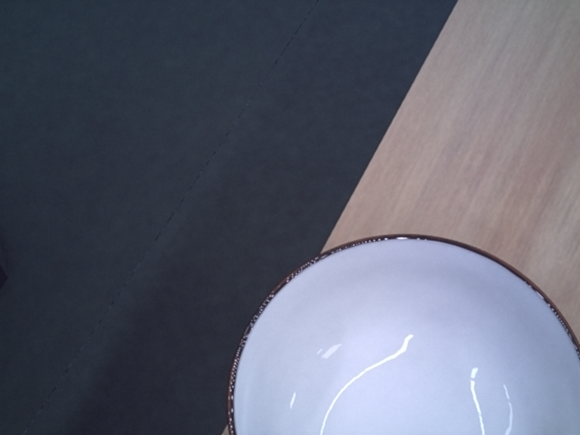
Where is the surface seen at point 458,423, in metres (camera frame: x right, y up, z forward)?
(0.060, -0.073, 0.448)

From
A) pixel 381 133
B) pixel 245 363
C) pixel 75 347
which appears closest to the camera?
pixel 245 363

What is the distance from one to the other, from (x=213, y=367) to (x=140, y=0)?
438mm

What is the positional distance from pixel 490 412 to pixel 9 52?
1035mm

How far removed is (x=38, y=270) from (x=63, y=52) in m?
0.258

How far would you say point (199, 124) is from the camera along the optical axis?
1333mm

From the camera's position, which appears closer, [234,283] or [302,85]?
[234,283]

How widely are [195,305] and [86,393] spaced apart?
13.5 cm

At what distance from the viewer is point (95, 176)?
130.9cm

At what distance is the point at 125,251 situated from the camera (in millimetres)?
1272

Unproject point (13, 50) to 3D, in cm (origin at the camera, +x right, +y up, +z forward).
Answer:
(-30.2, 18.2, 137.9)

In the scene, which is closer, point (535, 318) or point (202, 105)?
point (535, 318)

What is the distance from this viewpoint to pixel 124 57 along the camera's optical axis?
4.499ft

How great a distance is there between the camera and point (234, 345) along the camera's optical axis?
4.021ft

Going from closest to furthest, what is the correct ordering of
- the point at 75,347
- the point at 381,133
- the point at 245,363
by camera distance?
the point at 245,363 < the point at 75,347 < the point at 381,133

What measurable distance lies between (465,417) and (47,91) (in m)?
0.985

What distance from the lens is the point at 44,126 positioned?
4.385 ft

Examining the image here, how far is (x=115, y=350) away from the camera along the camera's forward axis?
1.226 meters

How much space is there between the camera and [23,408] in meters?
1.203

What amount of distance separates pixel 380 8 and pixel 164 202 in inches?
12.91

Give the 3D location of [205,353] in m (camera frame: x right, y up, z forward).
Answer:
(-0.082, -0.132, 1.223)

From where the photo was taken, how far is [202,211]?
1289 mm

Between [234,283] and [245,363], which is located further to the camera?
[234,283]
